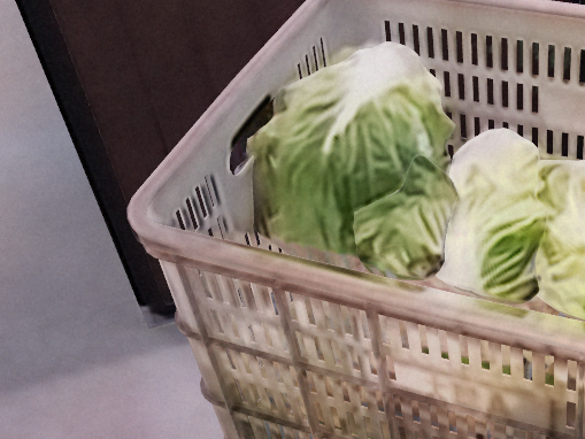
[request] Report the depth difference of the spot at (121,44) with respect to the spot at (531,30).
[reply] 15.2 inches.
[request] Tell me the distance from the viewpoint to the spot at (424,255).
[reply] 32.7 inches.
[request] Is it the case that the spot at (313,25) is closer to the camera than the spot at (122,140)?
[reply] Yes.
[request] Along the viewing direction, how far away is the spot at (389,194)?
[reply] 37.6 inches.
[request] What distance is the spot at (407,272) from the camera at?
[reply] 33.8 inches.
